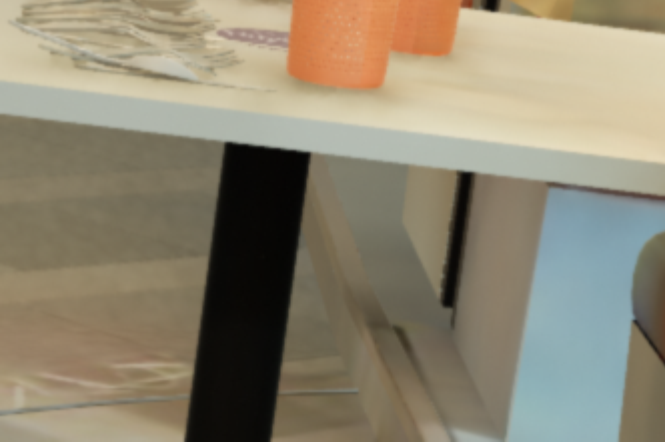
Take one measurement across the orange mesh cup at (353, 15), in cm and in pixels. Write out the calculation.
Actual size ≈ 8.2 cm
Opposite edges: (292, 5), (394, 22)
Size in the image = sqrt((394 - 292)^2 + (22 - 5)^2) = 103 px
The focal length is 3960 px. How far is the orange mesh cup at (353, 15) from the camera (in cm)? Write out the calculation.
Depth = focal length * actual size / size in the image = 3960 * 8.2 / 103 = 315.3 cm
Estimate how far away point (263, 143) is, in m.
2.974
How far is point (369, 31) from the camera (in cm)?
315.0
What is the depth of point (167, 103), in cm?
296.2
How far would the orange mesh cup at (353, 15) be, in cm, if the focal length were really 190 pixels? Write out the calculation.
Depth = focal length * actual size / size in the image = 190 * 8.2 / 103 = 15.1 cm
